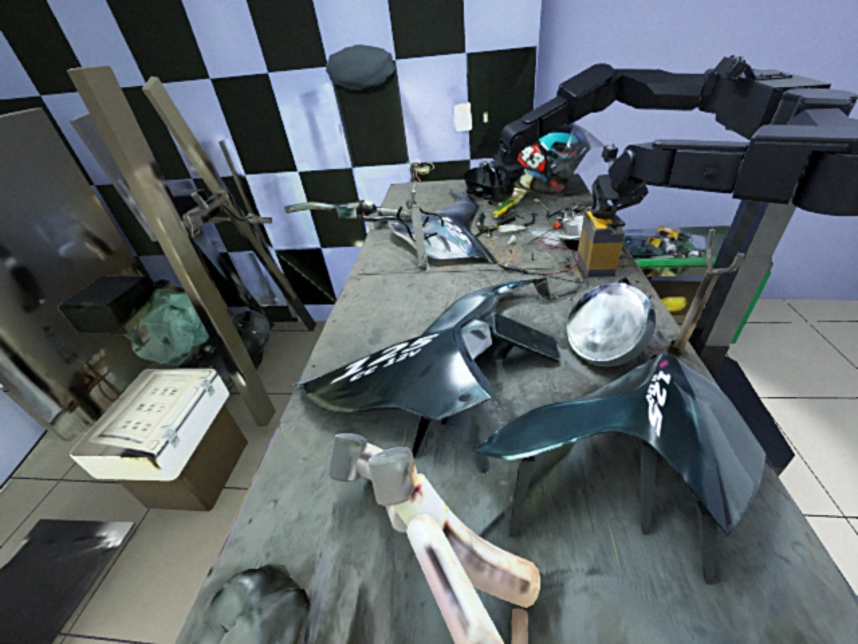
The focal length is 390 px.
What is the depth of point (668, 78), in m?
1.17
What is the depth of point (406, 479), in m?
0.43
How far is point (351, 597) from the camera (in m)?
0.50
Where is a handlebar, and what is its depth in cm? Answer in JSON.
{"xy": [373, 220], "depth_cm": 134.6}
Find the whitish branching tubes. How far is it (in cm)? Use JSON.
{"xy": [475, 561], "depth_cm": 43.0}
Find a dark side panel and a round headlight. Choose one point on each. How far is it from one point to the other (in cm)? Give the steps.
Dark side panel: at (704, 442), depth ~ 53.0 cm
Round headlight: at (603, 340), depth ~ 73.8 cm
Difference across the image ~ 13.5 cm
Depth difference = 73.8 - 53.0 = 20.8 cm
Straight-line distance = sqrt(difference across the image**2 + depth difference**2) = sqrt(13.5**2 + 20.8**2) = 24.8 cm
